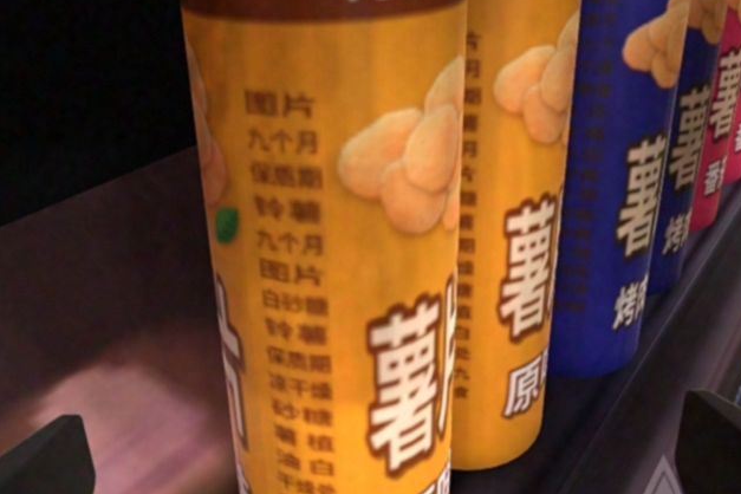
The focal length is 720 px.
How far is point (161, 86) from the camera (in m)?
0.54
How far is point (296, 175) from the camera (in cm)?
15.7
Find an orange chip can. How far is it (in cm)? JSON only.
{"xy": [340, 105], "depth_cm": 15.0}
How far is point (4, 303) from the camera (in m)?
0.38
